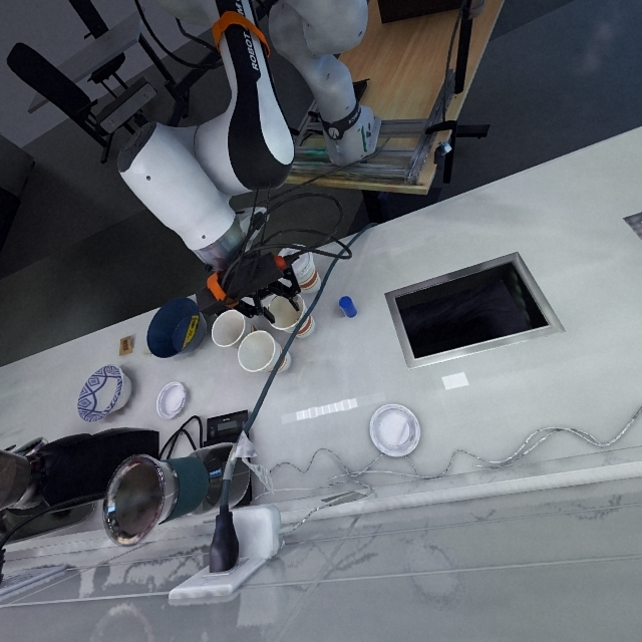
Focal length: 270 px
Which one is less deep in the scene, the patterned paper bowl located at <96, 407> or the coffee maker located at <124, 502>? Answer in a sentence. Between the patterned paper bowl located at <96, 407> and the coffee maker located at <124, 502>, the one more in the foreground is the coffee maker.
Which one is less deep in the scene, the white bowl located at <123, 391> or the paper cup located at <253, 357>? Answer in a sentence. Between the white bowl located at <123, 391> and the paper cup located at <253, 357>, the one more in the foreground is the paper cup.
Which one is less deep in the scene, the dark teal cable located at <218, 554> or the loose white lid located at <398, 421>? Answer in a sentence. Between the dark teal cable located at <218, 554> and the loose white lid located at <398, 421>, the one more in the foreground is the dark teal cable.
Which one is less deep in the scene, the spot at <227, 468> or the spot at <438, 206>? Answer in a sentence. Between the spot at <227, 468> and the spot at <438, 206>, the one more in the foreground is the spot at <227, 468>.
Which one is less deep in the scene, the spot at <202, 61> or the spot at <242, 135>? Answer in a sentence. Between the spot at <202, 61> and the spot at <242, 135>, the one more in the foreground is the spot at <242, 135>.
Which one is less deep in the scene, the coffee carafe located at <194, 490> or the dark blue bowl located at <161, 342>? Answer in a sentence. Between the coffee carafe located at <194, 490> and the dark blue bowl located at <161, 342>, the one more in the foreground is the coffee carafe.
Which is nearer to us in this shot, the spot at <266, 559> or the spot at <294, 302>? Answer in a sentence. Weighing the spot at <266, 559> against the spot at <294, 302> for camera distance, the nearer is the spot at <266, 559>.
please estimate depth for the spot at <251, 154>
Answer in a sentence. The z-distance from the camera to the spot at <251, 154> is 324 millimetres.
